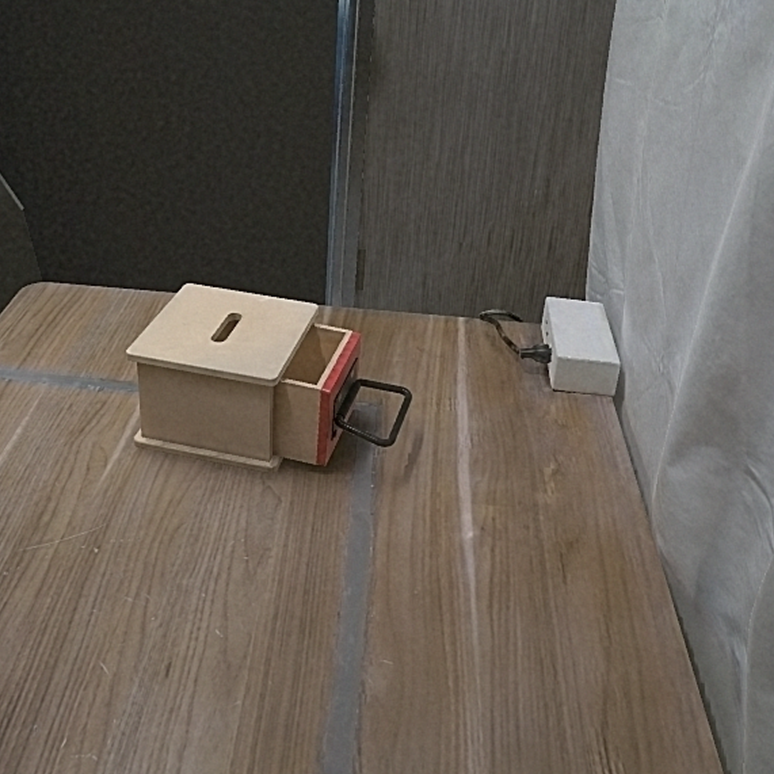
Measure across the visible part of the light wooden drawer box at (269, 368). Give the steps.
Actual size ≈ 18.2 cm
Edge pixels: (253, 470), (281, 298)
Size in pixels = √((281 - 253)² + (470 - 298)²) = 174 px
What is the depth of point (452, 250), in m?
2.498
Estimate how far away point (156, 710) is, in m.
0.692
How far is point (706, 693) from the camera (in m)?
0.814
